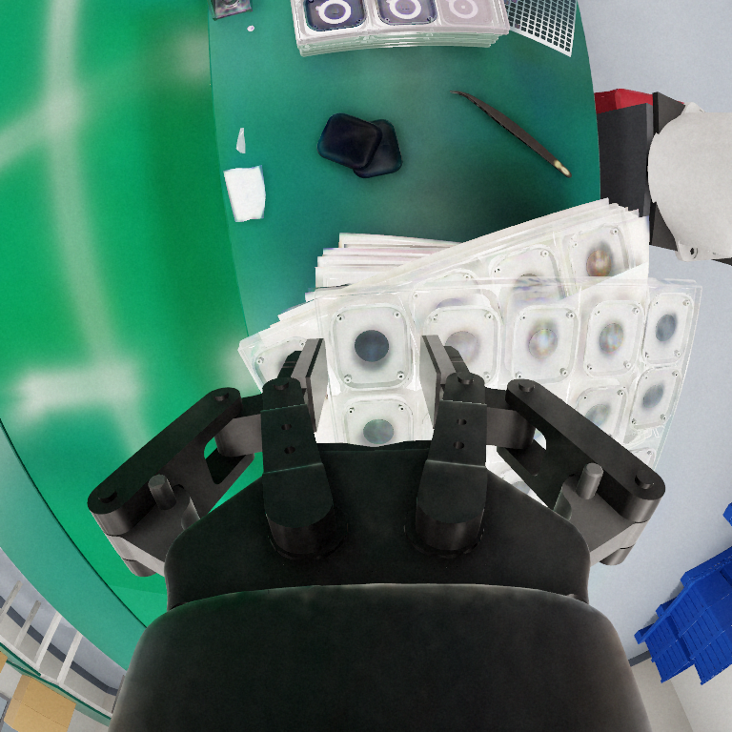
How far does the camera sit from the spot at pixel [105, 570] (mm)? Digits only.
521
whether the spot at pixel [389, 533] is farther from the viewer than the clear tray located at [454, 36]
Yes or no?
No.
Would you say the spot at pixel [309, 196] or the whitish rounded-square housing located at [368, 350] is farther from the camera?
spot at pixel [309, 196]
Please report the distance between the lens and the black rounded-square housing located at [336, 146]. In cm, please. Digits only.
26.4
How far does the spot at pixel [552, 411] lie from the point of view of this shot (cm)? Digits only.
9.6
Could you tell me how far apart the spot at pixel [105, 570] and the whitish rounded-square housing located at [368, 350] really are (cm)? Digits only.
71.6
